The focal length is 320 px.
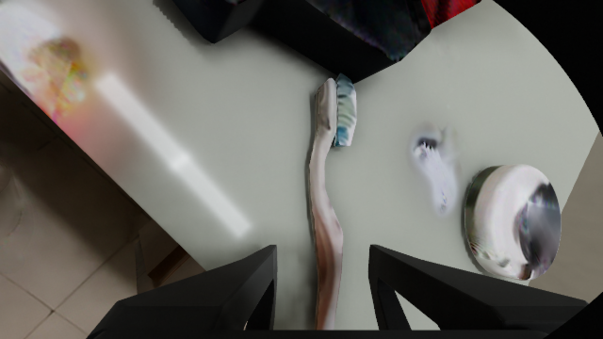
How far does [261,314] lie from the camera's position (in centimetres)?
10.5

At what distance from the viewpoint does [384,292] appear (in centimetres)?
11.2

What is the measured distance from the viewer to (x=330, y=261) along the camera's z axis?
143mm

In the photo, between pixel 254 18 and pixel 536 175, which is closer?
pixel 254 18

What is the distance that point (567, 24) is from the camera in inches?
0.55

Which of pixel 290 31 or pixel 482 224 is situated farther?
pixel 482 224

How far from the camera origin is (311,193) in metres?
0.145

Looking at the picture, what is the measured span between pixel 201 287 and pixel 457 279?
0.053 meters

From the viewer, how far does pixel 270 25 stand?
136mm

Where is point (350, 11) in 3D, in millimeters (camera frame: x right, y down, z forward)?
(19, -60, 123)

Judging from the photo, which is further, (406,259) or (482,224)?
(482,224)

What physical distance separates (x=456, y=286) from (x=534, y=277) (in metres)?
0.176

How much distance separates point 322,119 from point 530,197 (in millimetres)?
143

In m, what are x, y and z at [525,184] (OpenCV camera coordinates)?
(0.134, 0.009, 0.192)

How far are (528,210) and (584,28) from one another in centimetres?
21.9

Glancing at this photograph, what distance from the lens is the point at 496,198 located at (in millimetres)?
183

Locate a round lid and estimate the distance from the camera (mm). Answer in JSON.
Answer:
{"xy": [512, 212], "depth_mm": 185}

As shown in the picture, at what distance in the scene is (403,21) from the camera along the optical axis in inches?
5.24
